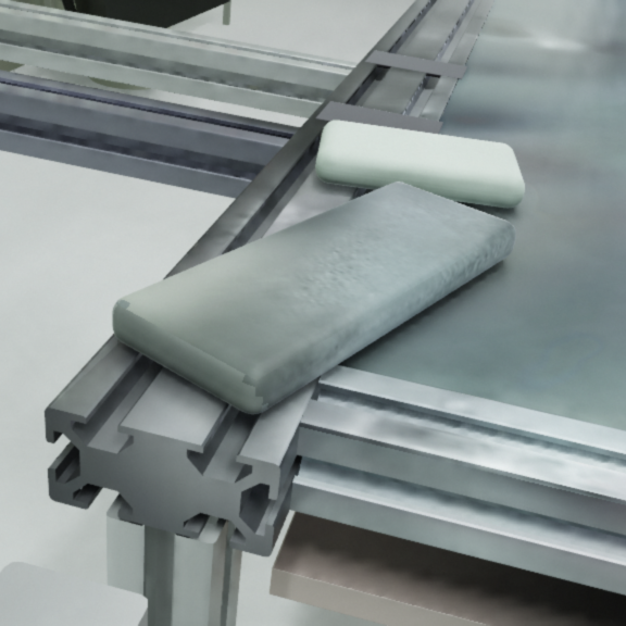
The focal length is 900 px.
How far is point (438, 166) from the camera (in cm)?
35.4
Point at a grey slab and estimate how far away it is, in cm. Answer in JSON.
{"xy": [364, 268], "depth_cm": 26.8}
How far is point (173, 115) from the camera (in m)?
0.427
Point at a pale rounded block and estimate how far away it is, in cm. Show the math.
Position in the image: (442, 175)
Opposite edges: (318, 149), (522, 178)
Size in pixels = √((522 - 318)² + (178 - 149)²) = 206 px
Physical size ≈ 8.1 cm
Depth = focal length × physical size / size in pixels = 900 × 8.1 / 206 = 35.4 cm
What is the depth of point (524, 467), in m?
0.219
